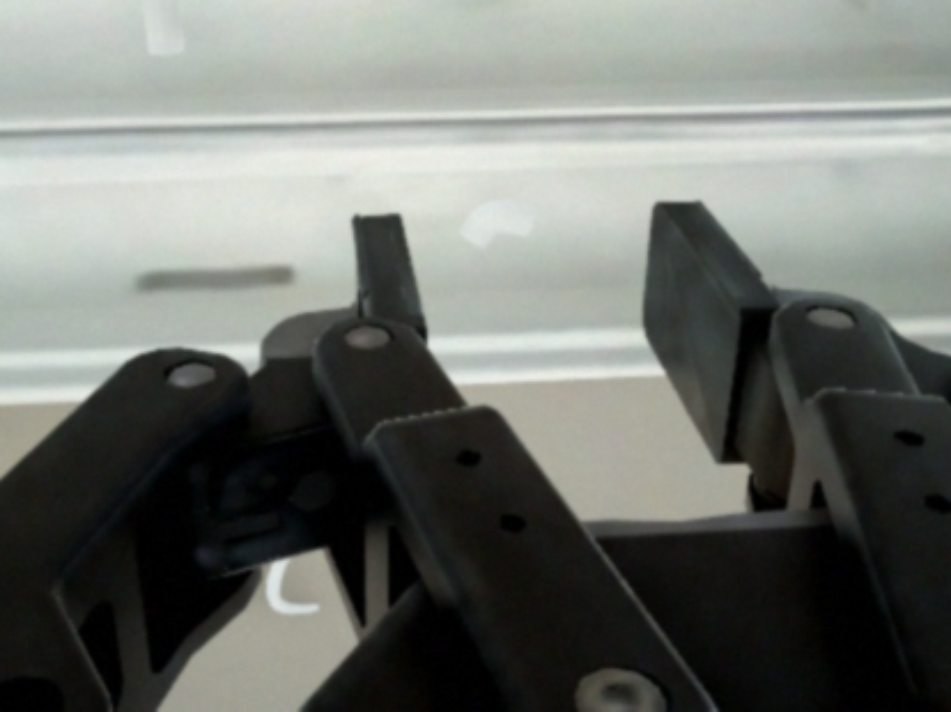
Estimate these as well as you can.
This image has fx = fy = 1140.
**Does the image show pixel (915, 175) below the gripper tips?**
no

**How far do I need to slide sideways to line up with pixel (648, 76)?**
right by 31 millimeters

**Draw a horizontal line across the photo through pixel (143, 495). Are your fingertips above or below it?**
above

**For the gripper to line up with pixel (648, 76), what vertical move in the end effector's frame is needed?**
up by 15 millimeters

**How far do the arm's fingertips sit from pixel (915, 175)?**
99 millimeters

